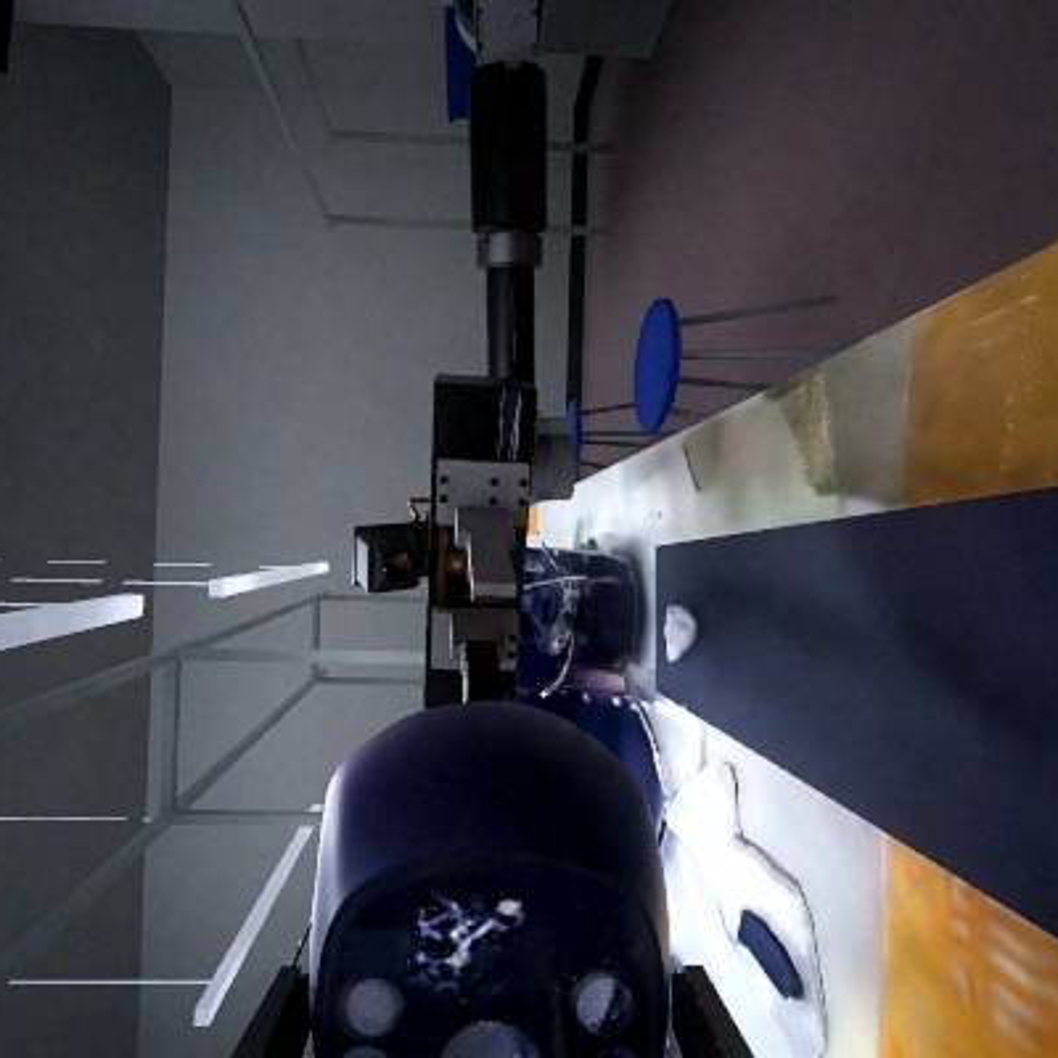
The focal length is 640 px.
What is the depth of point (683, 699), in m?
0.379
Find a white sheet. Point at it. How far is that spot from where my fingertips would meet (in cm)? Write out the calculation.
Where the fingertips would meet: at (492, 999), depth ≈ 13.8 cm
White sheet: at (720, 842), depth ≈ 32.0 cm
Forward = object depth - fingertip depth = 32.0 - 13.8 = 18.2 cm
Right of the fingertips ≈ 11.4 cm
Down from the fingertips ≈ 5.5 cm
Straight-line distance = √(forward² + right² + down²) = √(18.2² + 11.4² + 5.5²) = 22.2 cm
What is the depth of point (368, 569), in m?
0.269
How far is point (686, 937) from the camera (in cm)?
37.4
